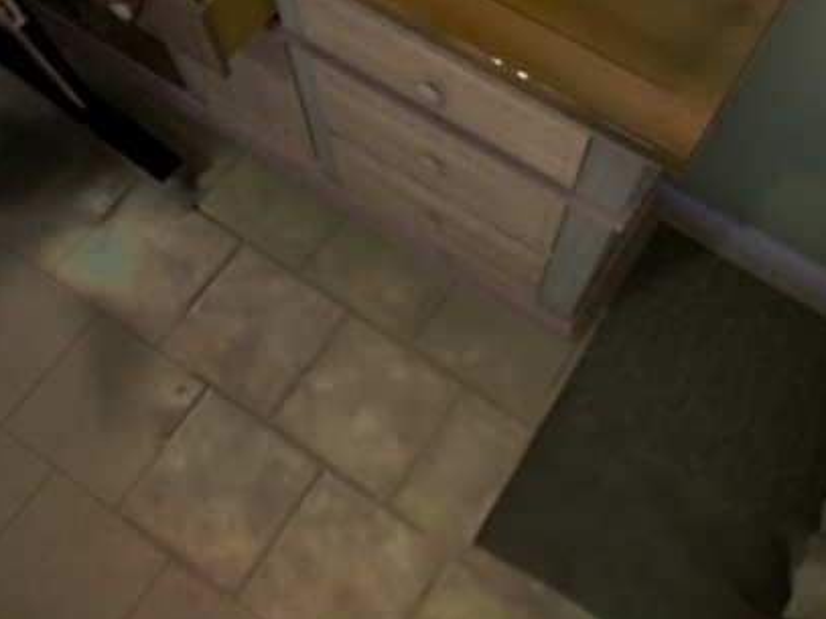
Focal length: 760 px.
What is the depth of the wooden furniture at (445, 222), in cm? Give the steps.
Real span ≈ 51.2 cm
Endpoints: (335, 158), (543, 279)
Span in pixels = sqrt((543 - 335)^2 + (279 - 158)^2) = 241 px
Depth = focal length * real span / span in pixels = 760 * 51.2 / 241 = 161.5 cm
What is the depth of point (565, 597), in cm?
154.4
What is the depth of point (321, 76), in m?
1.341
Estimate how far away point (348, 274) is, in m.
1.795
